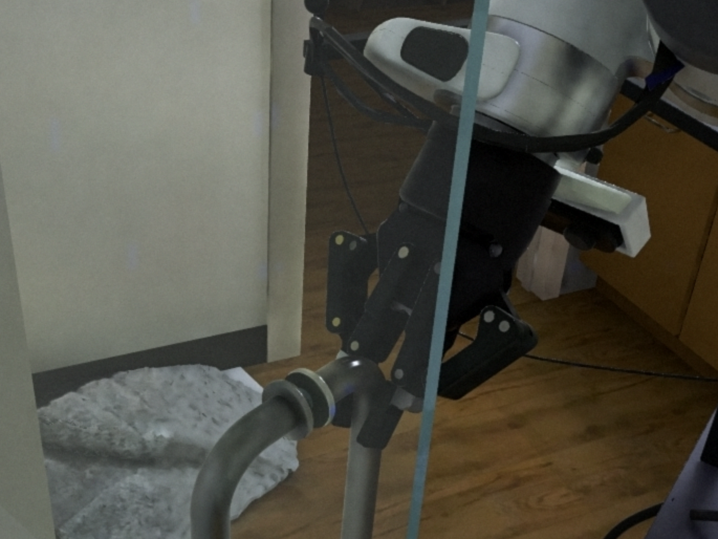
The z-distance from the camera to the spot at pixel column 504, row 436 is 219 centimeters.
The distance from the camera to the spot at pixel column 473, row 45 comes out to 32 centimeters.
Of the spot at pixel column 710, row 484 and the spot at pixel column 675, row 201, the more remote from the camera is the spot at pixel column 675, row 201.
